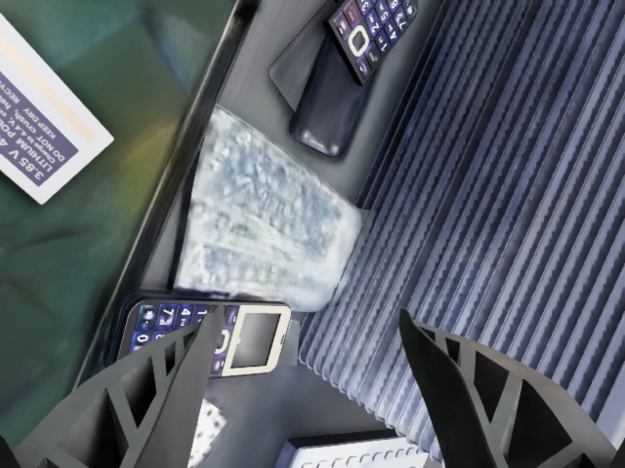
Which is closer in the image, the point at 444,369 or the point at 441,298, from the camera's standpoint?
the point at 444,369

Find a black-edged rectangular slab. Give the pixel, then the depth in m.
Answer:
[298, 442], 0.436 m

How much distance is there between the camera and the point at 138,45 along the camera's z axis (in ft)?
0.921

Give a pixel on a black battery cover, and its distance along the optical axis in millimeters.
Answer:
(329, 90), 337 millimeters

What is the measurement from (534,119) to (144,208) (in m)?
0.251

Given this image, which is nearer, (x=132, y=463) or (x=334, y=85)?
(x=132, y=463)

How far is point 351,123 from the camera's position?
0.360 meters

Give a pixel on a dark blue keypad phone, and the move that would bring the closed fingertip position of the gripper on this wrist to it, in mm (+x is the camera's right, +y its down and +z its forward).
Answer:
(361, 42), offset (30, -143, 196)

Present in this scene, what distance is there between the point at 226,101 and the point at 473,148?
168 millimetres

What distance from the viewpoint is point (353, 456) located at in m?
0.480

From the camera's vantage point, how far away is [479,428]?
0.085 metres

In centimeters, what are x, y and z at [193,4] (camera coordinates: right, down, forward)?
(-6.9, -13.3, 29.4)

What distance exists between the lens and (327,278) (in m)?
0.376

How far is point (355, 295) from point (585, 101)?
0.195 metres

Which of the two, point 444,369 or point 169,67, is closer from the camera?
point 444,369

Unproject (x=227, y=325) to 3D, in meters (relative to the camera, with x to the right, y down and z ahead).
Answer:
(-0.054, 0.058, 0.323)

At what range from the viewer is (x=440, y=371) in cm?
10.7

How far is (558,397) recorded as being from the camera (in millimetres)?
92

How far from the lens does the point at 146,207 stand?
314 mm

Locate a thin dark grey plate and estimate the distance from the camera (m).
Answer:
[290, 60], 0.315 m

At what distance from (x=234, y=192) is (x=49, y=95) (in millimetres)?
106

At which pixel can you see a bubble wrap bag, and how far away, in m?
(237, 191), 0.295 m
